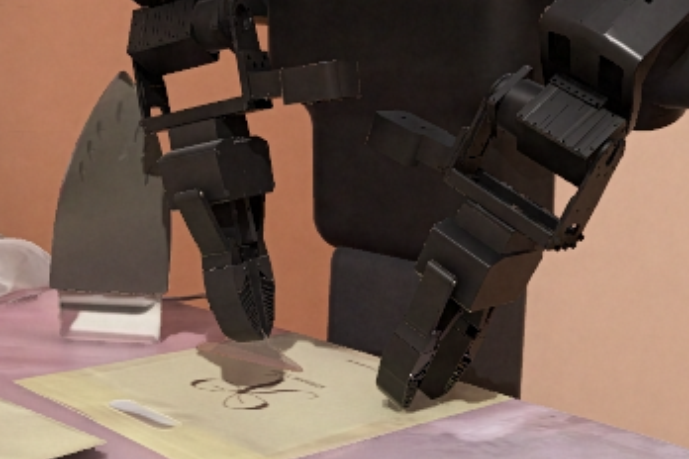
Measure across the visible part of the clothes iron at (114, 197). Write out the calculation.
Physical size ~ 25.7 cm
Edge pixels: (105, 341), (123, 71)
Size in pixels = sqrt((123 - 105)**2 + (341 - 71)**2) = 271 px
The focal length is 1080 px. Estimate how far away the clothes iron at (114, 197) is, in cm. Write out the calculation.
Depth = focal length * physical size / size in pixels = 1080 * 25.7 / 271 = 102.4 cm
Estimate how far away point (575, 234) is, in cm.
76.3
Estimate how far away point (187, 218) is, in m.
0.811
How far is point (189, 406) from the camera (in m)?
0.820
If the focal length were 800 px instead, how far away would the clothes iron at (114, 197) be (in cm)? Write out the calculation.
Depth = focal length * physical size / size in pixels = 800 * 25.7 / 271 = 75.9 cm
